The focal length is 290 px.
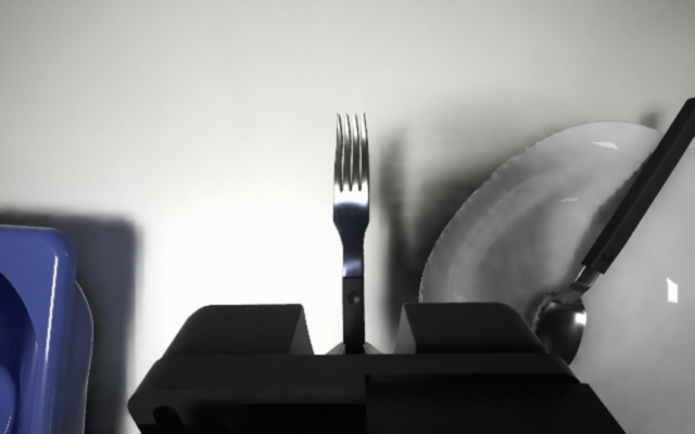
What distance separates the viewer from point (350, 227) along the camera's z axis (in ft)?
0.507

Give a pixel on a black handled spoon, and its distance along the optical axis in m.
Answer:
(554, 330), 0.209 m

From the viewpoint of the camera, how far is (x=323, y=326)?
0.712 ft

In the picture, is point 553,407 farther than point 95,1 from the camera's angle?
No

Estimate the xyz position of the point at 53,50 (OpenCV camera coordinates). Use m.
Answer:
(-0.225, -0.128, 0.226)

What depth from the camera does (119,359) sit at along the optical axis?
217 millimetres

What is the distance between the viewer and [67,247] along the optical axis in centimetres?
17.6

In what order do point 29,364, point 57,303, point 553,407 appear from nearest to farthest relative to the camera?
point 553,407 → point 57,303 → point 29,364

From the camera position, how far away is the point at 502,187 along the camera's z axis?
18.5 centimetres

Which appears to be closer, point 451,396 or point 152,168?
point 451,396

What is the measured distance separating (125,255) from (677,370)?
39.1 cm

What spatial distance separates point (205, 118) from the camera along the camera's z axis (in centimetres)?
22.3

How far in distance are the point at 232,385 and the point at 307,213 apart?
185 mm

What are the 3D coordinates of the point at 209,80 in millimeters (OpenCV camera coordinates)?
(-105, -104, 225)

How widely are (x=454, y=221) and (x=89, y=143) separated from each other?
271 millimetres

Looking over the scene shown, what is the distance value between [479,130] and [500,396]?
0.220m

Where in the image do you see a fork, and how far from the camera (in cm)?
(351, 191), 15.7 cm

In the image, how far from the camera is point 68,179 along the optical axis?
222 mm

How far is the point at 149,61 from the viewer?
22.5cm
